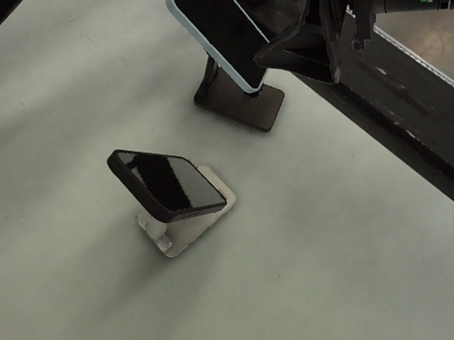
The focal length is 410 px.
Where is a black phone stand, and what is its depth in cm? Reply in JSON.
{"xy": [242, 107], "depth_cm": 55.8}
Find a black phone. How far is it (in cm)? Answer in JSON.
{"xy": [154, 177], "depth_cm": 34.9}
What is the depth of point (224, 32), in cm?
45.7
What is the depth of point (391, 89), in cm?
60.1
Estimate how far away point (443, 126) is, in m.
0.58
